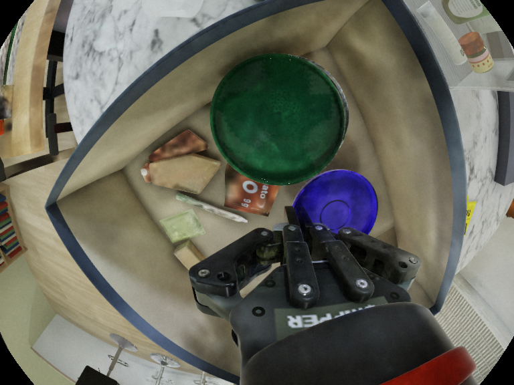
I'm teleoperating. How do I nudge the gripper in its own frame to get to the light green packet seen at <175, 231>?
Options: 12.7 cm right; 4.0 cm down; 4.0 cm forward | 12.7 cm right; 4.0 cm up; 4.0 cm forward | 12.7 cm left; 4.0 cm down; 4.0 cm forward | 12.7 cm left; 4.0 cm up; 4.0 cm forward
12.7 cm left; 4.0 cm down; 4.0 cm forward
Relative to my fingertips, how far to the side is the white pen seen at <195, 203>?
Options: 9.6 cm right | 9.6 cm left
9.6 cm left
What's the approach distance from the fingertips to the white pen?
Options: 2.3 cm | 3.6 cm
3.6 cm
